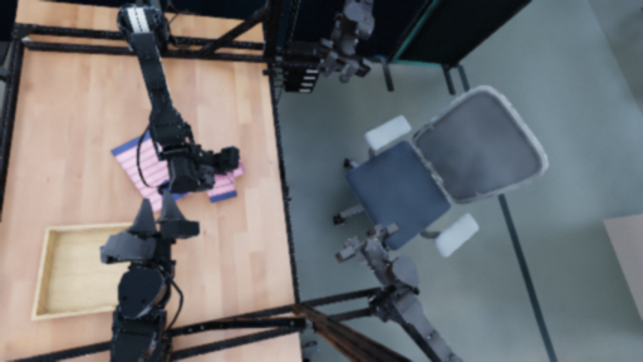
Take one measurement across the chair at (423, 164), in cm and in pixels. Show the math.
Actual size ≈ 68.2 cm
Edges: (387, 122), (478, 229)
Apparent size = sqrt((478 - 387)^2 + (229 - 122)^2) = 140 px
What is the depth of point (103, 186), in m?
0.81
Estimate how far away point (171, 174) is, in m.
0.63
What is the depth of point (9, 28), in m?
1.55
